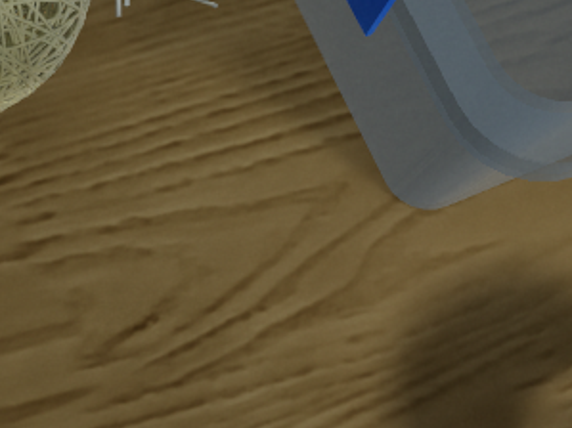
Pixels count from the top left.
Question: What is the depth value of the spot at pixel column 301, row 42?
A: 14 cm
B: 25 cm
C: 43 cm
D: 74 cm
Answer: C: 43 cm

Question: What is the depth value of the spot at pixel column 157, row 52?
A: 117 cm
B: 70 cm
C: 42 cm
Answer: C: 42 cm

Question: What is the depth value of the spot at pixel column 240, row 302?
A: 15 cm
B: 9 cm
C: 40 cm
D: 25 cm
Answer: C: 40 cm

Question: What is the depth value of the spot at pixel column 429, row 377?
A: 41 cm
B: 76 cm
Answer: A: 41 cm

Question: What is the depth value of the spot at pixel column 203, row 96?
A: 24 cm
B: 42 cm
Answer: B: 42 cm

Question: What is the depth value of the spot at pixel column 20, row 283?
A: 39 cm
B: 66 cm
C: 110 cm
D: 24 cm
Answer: A: 39 cm

